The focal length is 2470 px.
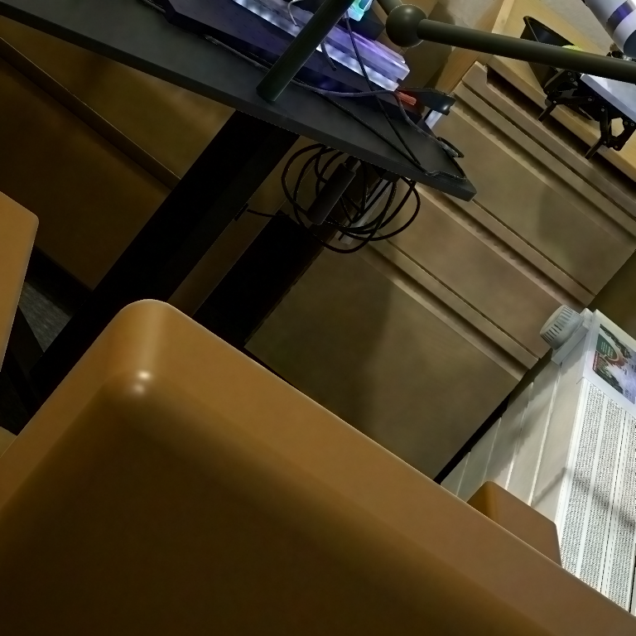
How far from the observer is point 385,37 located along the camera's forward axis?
3.720 metres

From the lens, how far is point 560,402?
132.66 inches

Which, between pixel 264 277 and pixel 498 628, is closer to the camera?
pixel 498 628

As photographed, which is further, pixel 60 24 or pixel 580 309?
pixel 580 309

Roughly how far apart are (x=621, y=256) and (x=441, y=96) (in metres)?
0.738

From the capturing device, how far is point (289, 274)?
13.877ft

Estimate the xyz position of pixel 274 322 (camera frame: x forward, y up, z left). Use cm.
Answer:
(405.8, -0.7, 7.1)

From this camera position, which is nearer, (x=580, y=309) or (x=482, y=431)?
(x=580, y=309)

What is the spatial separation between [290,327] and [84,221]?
39.9 cm

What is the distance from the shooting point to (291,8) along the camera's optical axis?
3.134 meters

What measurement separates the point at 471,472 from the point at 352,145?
72.4 centimetres

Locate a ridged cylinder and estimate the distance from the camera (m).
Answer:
(560, 324), 3.575 m

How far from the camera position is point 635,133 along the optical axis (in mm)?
4077

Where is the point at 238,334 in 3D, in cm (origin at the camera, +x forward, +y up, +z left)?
(434.7, -2.8, 14.1)

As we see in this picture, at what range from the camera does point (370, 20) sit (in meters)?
3.204

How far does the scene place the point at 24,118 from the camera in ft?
12.651

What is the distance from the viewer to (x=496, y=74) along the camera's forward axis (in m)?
3.977

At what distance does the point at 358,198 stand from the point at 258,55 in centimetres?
99.9
